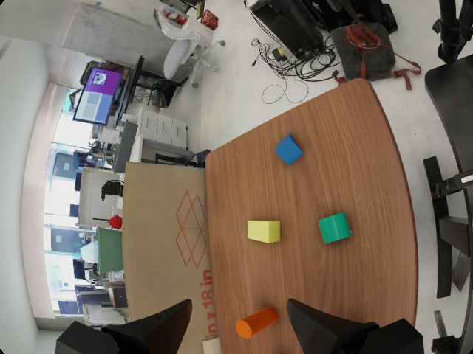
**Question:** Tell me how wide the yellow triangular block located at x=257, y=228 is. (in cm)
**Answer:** Best guess: 2.9 centimeters.

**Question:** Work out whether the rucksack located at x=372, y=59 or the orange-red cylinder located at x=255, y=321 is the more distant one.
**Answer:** The rucksack, by depth.

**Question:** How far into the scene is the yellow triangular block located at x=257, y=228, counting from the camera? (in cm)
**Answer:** The depth is 28.0 centimeters.

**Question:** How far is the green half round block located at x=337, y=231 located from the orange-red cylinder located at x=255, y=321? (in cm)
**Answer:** Best guess: 15.7 centimeters.

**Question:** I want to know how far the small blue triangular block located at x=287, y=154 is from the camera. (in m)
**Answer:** Approximately 0.269 meters.

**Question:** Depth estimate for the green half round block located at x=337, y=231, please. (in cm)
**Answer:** Close to 19.8 centimeters.

